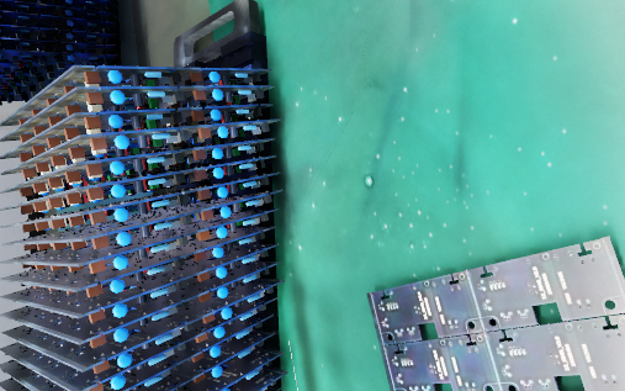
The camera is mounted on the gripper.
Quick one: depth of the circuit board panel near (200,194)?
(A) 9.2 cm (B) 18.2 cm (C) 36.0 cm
C

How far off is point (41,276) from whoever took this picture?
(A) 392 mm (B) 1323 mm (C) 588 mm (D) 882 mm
A

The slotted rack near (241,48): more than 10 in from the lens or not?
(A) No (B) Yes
B

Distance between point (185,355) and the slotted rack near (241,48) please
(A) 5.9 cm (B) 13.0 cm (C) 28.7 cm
C

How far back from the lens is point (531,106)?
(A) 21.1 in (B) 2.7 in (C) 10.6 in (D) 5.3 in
C

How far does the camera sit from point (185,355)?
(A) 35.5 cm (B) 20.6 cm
A

